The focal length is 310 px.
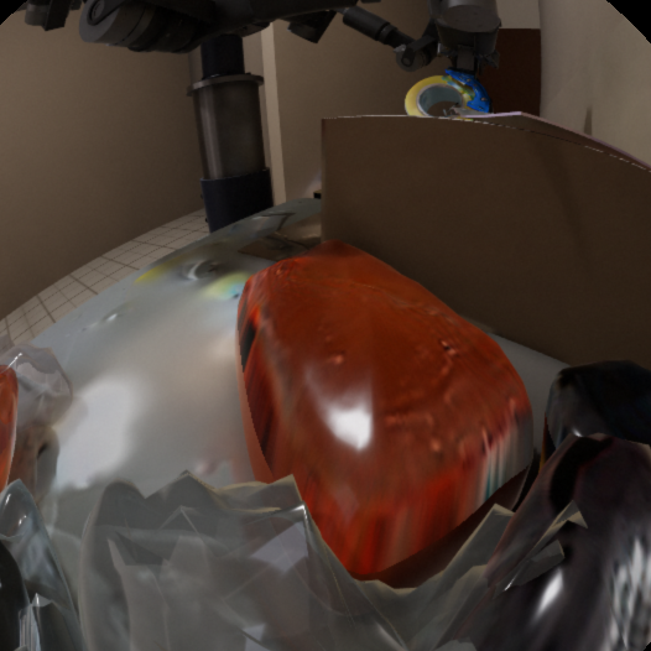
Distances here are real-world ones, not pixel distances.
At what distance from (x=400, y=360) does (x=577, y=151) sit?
16.6 centimetres

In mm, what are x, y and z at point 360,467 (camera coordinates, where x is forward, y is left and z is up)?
(92, -12, -45)

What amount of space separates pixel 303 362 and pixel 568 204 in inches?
7.22

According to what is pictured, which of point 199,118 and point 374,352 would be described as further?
point 199,118

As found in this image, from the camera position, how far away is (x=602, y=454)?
4.9 cm

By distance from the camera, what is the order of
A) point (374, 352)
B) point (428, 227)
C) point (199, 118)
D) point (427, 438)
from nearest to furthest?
1. point (427, 438)
2. point (374, 352)
3. point (428, 227)
4. point (199, 118)

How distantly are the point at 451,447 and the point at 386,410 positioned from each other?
0.086ft

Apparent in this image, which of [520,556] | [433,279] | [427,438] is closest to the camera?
[520,556]

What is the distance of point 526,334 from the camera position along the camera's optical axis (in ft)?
0.66

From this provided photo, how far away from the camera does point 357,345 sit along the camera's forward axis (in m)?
0.13

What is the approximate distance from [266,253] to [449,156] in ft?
0.76

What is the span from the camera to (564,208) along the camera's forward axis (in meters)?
0.14

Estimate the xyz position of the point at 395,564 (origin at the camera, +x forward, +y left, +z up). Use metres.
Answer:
(0.075, -0.023, -0.075)

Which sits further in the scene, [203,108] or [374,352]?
[203,108]

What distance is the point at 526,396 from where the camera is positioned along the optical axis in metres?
0.11

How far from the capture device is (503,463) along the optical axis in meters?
0.10

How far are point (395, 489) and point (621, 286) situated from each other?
0.650 feet

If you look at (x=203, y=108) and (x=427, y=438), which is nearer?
(x=427, y=438)

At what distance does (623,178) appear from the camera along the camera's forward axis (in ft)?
0.35

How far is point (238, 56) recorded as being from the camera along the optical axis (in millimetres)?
494

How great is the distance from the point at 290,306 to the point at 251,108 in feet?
2.11

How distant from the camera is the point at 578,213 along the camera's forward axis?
13.8 centimetres

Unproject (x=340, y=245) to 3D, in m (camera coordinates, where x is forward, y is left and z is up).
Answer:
(0.213, -0.011, 0.056)
